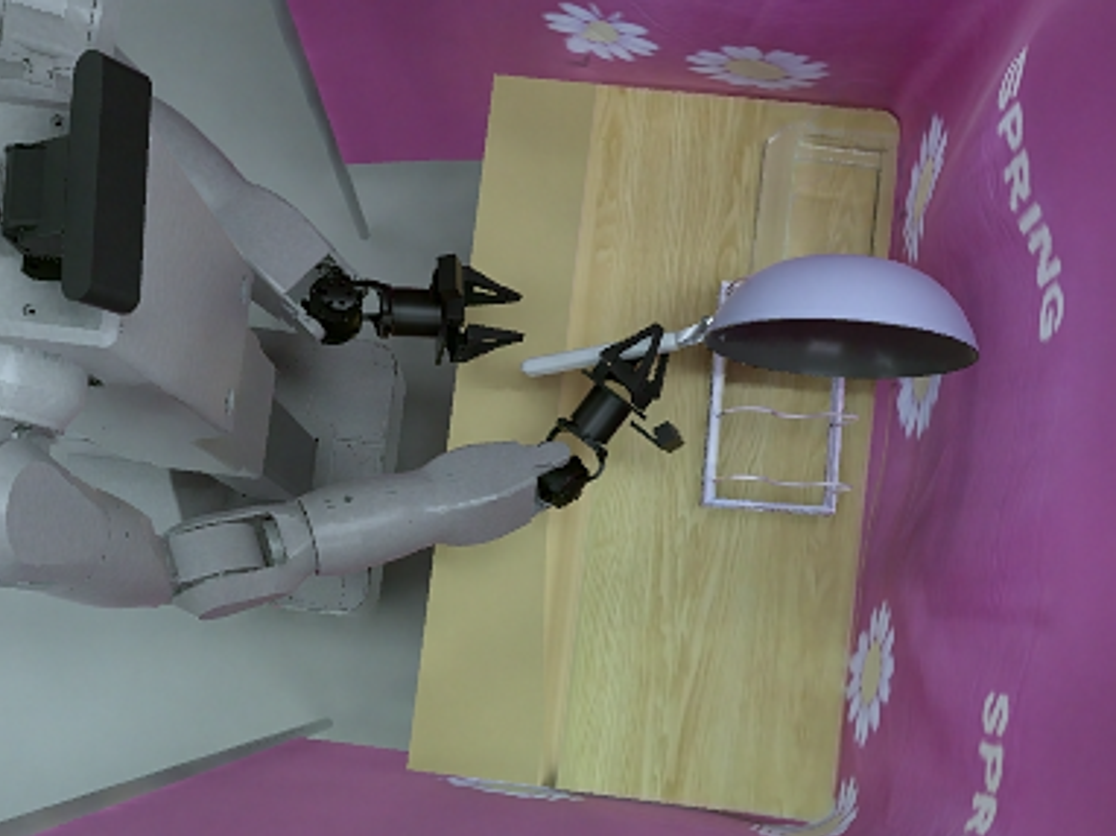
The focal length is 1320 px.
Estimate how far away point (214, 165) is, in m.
1.492
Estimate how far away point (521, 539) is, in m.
1.895
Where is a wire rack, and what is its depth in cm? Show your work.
Position in the image: (831, 451)
Endpoints: (707, 430), (841, 442)
Apparent size = √((841 - 707)² + (442 - 430)²) = 135 px
True size ≈ 19.0 cm
Distance = focal length × true size / apparent size = 1320 × 19.0 / 135 = 185.8 cm
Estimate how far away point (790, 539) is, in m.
1.900
